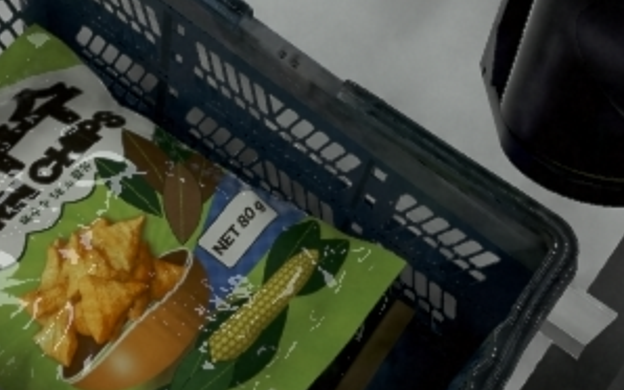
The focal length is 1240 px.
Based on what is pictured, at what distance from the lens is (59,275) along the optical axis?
20.71 inches

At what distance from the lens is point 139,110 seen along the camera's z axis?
667 millimetres

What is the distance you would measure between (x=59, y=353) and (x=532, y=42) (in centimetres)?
23.2

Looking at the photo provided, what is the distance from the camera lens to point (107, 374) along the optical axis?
50.9cm

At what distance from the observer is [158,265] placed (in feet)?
1.78

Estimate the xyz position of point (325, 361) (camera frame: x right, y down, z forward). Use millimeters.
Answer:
(6, 72, 542)

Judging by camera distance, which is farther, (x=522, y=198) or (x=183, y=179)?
(x=183, y=179)

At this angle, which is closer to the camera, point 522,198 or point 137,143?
point 522,198

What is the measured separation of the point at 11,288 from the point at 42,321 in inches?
0.84

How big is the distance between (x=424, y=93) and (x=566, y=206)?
0.10m

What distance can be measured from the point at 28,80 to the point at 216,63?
11.4cm

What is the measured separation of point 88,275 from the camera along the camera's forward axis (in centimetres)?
52.6

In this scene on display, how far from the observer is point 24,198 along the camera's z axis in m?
0.55

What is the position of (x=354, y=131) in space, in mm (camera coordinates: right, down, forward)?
(19, -28, 538)

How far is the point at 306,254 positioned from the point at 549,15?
0.505 feet

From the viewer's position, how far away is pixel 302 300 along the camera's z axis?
0.55 metres

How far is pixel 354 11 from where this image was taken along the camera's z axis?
73.8 centimetres

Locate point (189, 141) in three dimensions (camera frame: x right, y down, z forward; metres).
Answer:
(-0.066, -0.029, 0.668)

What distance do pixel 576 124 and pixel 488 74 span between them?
0.260ft

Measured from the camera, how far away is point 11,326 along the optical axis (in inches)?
20.52
